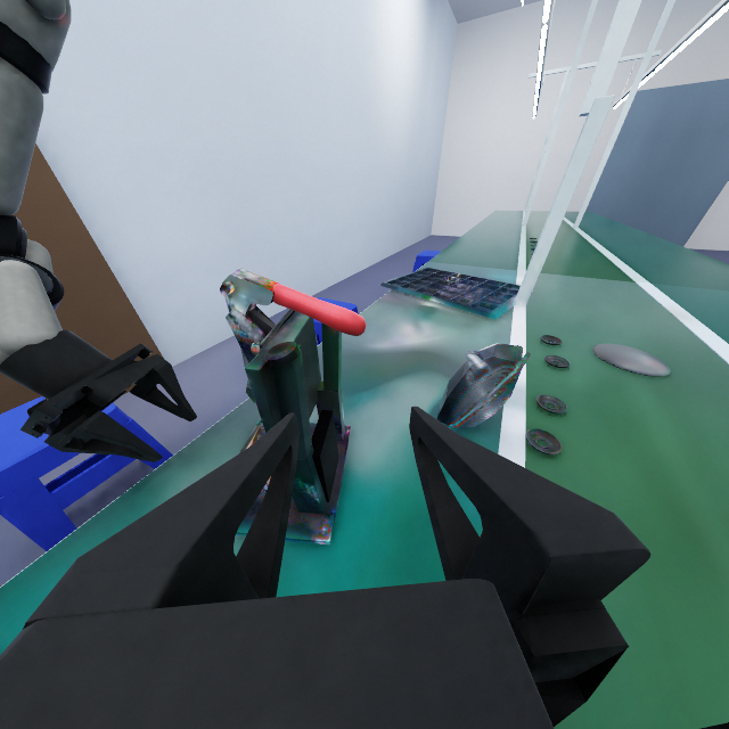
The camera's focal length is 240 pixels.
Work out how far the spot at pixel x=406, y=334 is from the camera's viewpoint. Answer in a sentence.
From where the picture was taken, the spot at pixel x=406, y=334 is about 582 mm away.
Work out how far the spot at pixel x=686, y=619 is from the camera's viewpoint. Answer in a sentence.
From where the picture was taken, the spot at pixel x=686, y=619 is about 194 mm away.
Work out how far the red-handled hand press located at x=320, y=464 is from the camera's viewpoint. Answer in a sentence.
From where the picture was taken, the red-handled hand press located at x=320, y=464 is about 220 mm away.
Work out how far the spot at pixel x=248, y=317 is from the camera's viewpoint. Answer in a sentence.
From where the picture was taken, the spot at pixel x=248, y=317 is about 179 mm away.
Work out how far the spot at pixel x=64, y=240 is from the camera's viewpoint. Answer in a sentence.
From where the picture was taken, the spot at pixel x=64, y=240 is about 1074 mm away.
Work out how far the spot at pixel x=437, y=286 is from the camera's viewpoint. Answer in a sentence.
From where the picture was taken, the spot at pixel x=437, y=286 is about 839 mm away.
